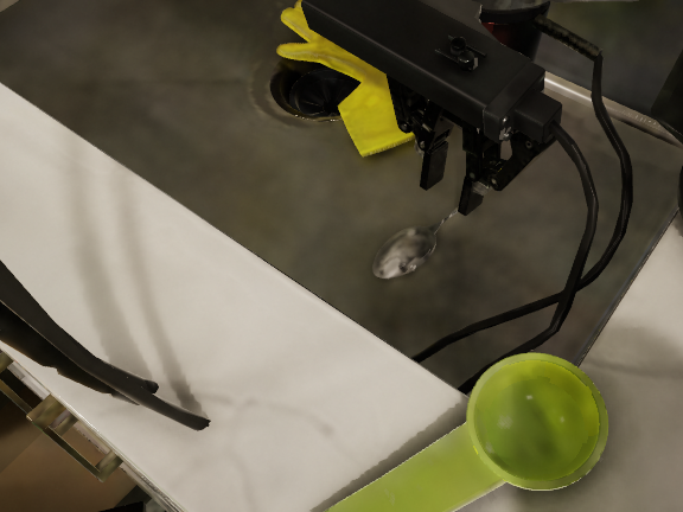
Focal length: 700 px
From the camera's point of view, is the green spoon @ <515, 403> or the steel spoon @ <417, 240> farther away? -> The steel spoon
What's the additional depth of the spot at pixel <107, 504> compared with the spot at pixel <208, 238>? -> Approximately 88.9 cm
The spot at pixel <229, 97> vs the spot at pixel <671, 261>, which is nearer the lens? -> The spot at pixel <671, 261>
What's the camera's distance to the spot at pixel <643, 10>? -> Approximately 53.9 cm
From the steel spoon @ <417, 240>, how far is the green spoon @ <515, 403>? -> Approximately 32.8 cm
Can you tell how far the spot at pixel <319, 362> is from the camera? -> Approximately 24.2 cm
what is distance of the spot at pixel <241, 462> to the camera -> Approximately 22.5 cm
